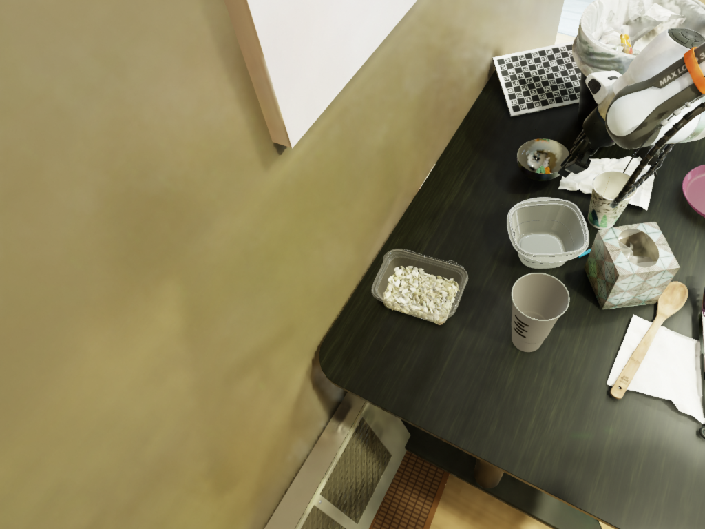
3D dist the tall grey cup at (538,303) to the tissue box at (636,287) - 19.0 cm
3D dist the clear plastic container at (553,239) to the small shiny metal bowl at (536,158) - 25.3 cm
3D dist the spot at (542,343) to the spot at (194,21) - 84.9 cm
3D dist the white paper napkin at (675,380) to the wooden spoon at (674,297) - 18.4 cm
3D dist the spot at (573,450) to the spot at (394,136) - 69.4 cm
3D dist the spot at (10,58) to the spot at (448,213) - 99.6 cm
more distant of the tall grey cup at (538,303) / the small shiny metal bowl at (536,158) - the small shiny metal bowl
